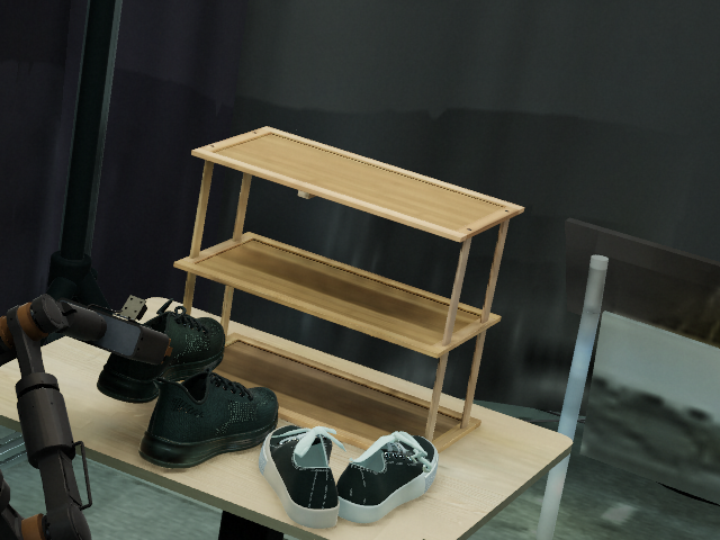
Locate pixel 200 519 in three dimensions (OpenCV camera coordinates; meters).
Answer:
(-0.342, 0.535, 4.676)

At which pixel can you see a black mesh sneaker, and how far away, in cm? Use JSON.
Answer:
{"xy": [185, 438], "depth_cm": 304.4}

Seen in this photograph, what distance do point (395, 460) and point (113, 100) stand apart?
2.180 m

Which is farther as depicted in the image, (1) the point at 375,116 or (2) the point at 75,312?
(1) the point at 375,116

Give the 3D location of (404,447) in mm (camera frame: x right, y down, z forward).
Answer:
(64, 255, 3134)

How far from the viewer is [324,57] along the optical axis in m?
4.904

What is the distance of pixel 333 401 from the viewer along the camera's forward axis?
335.7 cm

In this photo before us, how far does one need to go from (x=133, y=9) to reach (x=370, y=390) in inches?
70.85

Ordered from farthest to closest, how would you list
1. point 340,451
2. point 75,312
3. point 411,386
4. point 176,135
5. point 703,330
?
point 176,135
point 703,330
point 411,386
point 340,451
point 75,312

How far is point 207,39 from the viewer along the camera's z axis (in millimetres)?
4868

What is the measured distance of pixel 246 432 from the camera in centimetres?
313.9

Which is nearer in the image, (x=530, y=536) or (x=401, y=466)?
(x=401, y=466)

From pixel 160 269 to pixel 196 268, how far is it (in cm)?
182.5

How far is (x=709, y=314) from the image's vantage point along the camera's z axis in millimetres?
4612

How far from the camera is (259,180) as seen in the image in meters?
4.993

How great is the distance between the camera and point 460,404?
135.46 inches

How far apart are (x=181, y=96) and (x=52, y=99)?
0.968ft

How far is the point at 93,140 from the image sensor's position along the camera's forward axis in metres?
4.633
